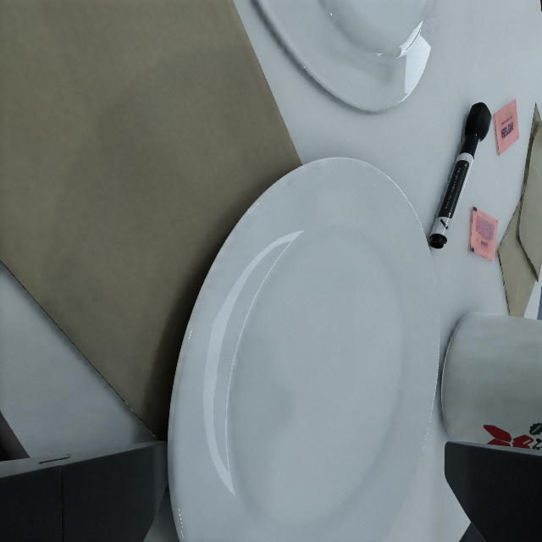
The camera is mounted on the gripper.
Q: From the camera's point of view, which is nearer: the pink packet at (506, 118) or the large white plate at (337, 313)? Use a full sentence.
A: Of the pink packet at (506, 118) and the large white plate at (337, 313), the shallower in depth is the large white plate.
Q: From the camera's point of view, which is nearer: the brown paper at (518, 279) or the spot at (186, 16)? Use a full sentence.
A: Of the brown paper at (518, 279) and the spot at (186, 16), the shallower in depth is the spot at (186, 16).
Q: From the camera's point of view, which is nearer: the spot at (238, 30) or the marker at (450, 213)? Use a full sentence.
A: Of the spot at (238, 30) and the marker at (450, 213), the shallower in depth is the spot at (238, 30).
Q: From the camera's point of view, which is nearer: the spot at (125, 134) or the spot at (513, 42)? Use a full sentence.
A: Of the spot at (125, 134) and the spot at (513, 42), the shallower in depth is the spot at (125, 134).
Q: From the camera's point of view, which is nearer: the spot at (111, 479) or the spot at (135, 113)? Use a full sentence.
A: Of the spot at (111, 479) and the spot at (135, 113), the shallower in depth is the spot at (111, 479).
